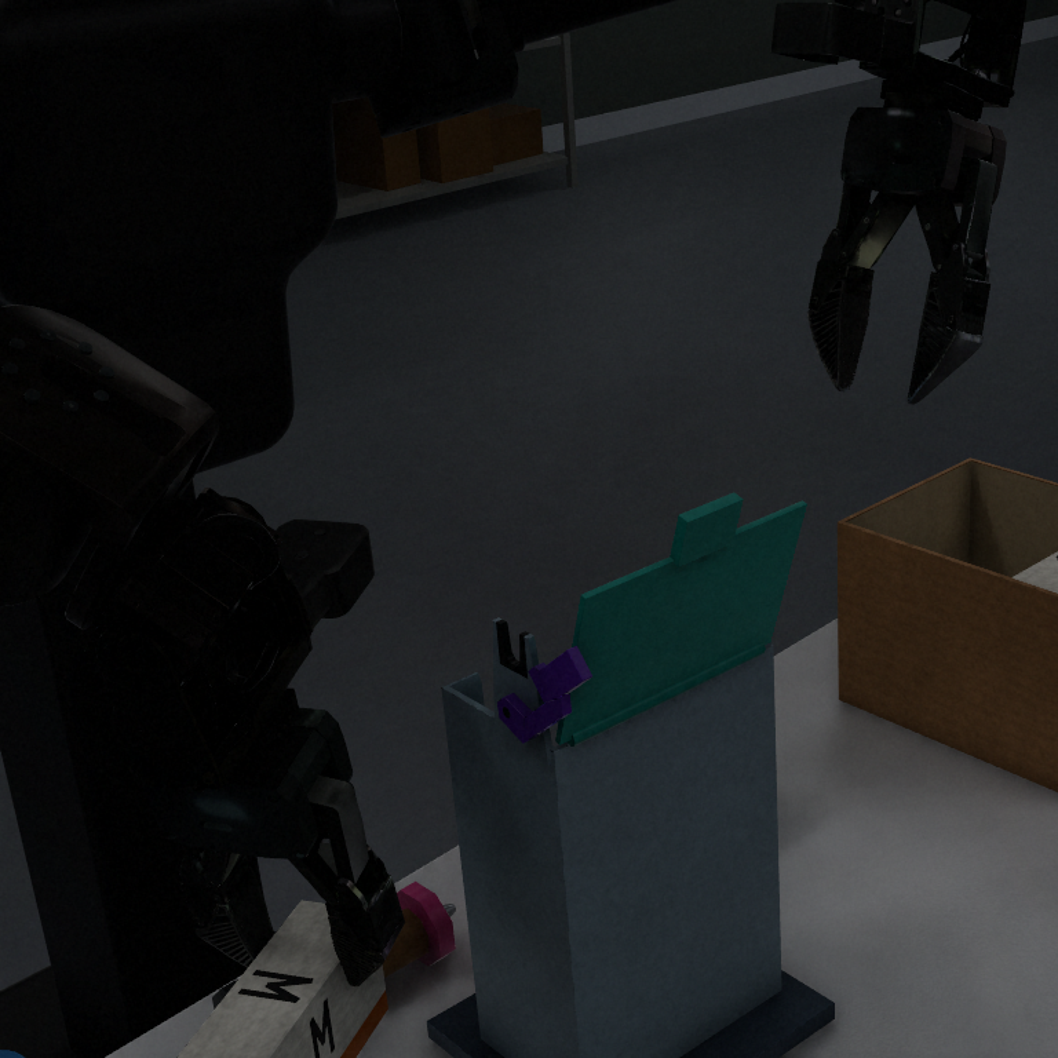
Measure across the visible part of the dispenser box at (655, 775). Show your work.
Physical span ≈ 17.8 cm
Edges: (450, 775), (776, 775)
Span in the image = 776 - 450 = 326 px
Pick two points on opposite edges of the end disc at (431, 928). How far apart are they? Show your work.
Physical span ≈ 4.9 cm
Edges: (416, 881), (441, 958)
Span in the image = sqrt((441 - 416)^2 + (958 - 881)^2) = 81 px
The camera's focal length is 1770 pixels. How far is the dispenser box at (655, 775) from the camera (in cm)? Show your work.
Depth = focal length * physical span / span in the image = 1770 * 17.8 / 326 = 96.6 cm
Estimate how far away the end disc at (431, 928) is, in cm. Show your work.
Depth = focal length * physical span / span in the image = 1770 * 4.9 / 81 = 107.1 cm
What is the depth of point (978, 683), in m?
1.259
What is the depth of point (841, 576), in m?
1.323
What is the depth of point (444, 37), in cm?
129.4
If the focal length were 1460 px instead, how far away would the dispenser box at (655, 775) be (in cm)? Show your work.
Depth = focal length * physical span / span in the image = 1460 * 17.8 / 326 = 79.7 cm
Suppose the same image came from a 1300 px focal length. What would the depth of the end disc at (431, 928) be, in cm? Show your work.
Depth = focal length * physical span / span in the image = 1300 * 4.9 / 81 = 78.6 cm
